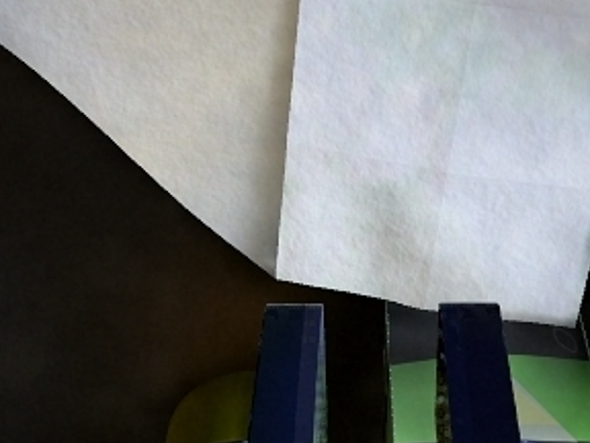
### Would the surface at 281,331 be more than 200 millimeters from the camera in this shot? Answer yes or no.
no

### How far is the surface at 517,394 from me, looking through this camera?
298 millimeters, roughly.

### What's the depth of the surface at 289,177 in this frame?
That's 310 millimeters.

